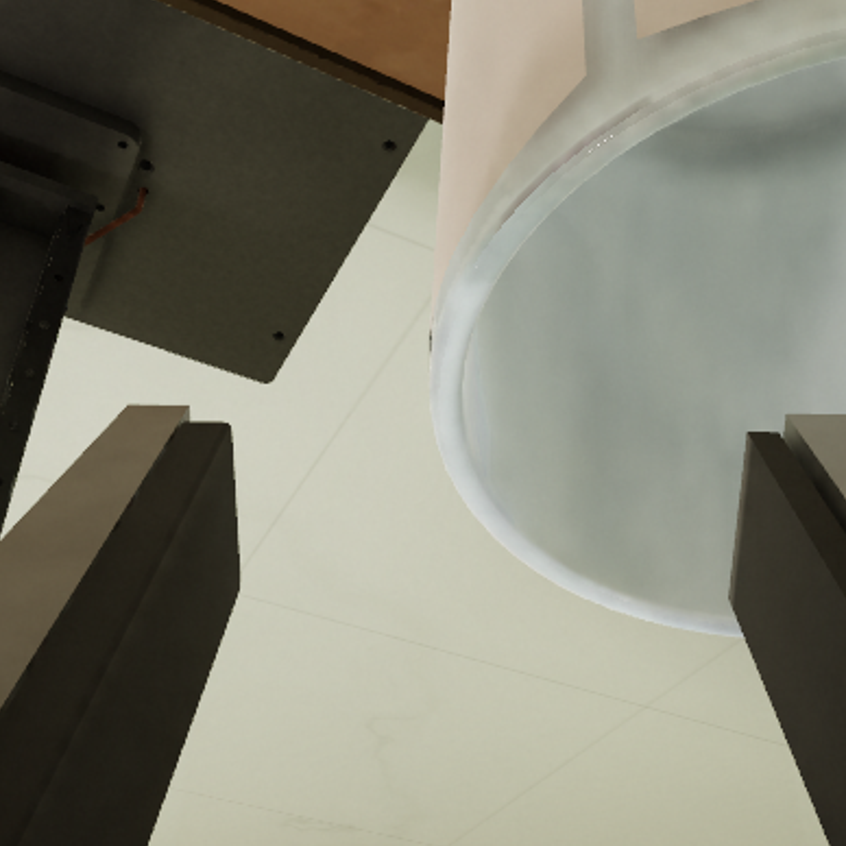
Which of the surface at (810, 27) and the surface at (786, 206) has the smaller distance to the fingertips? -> the surface at (810, 27)
